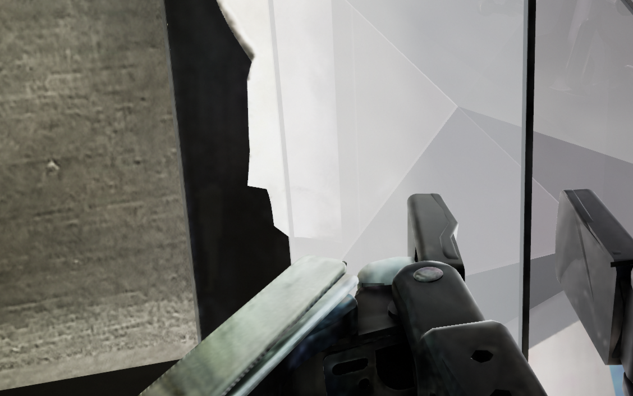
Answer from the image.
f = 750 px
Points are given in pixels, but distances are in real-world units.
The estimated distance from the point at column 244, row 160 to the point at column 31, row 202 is 22.2 centimetres.
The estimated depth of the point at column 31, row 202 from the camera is 72.6 centimetres.
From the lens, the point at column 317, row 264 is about 12.3 centimetres away.
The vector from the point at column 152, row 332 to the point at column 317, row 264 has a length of 71.7 centimetres.
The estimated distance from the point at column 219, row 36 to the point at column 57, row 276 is 30.5 centimetres.
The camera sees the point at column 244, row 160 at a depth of 66.5 centimetres.
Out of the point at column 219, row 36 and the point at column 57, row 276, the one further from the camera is the point at column 57, row 276.
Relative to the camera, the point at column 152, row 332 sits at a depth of 80.6 centimetres.
